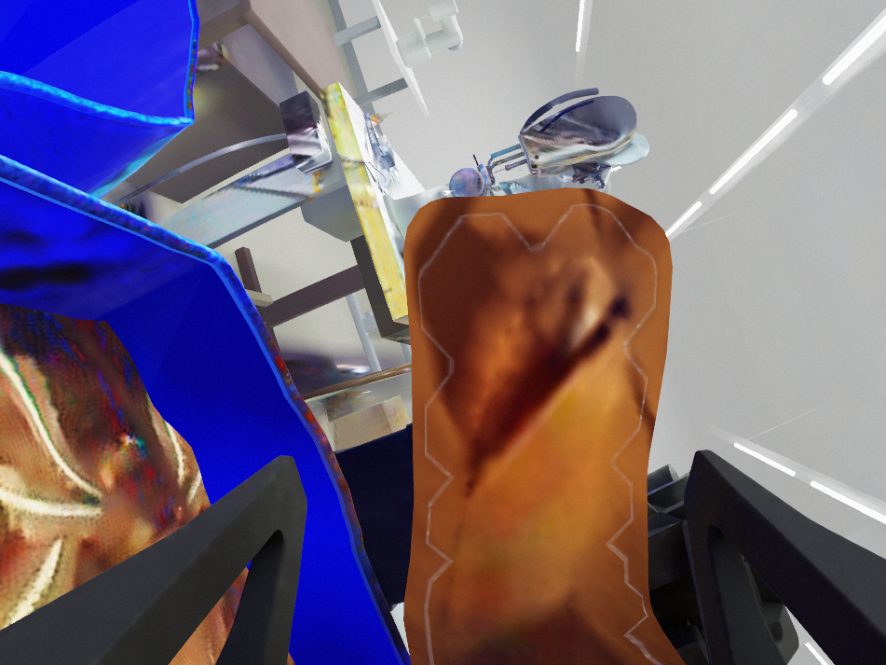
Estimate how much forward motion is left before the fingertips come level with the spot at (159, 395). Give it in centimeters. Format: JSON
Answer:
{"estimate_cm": 27.2}
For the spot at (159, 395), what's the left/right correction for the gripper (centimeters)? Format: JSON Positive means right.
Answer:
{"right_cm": -29.1}
